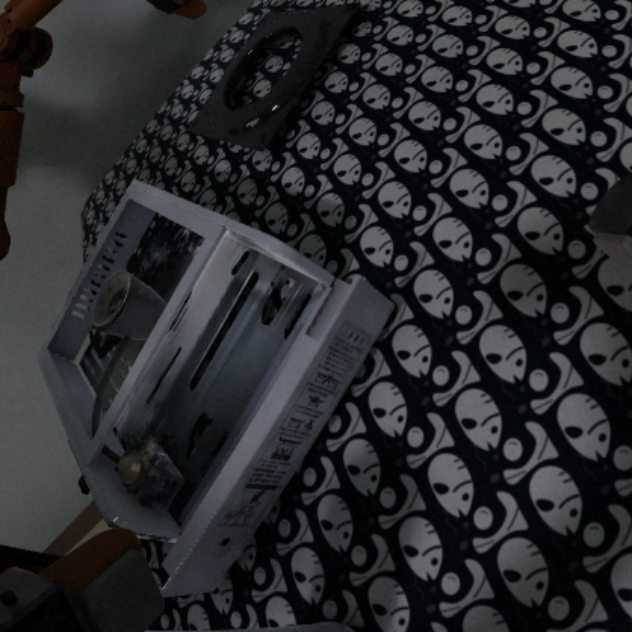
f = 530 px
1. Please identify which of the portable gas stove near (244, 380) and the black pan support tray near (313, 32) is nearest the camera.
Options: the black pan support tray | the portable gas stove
the portable gas stove
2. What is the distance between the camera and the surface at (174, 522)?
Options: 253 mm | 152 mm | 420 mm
420 mm
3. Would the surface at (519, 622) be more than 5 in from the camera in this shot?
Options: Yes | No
Yes
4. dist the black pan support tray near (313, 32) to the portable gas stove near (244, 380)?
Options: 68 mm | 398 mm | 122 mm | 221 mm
398 mm
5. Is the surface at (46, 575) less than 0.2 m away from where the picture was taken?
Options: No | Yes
Yes
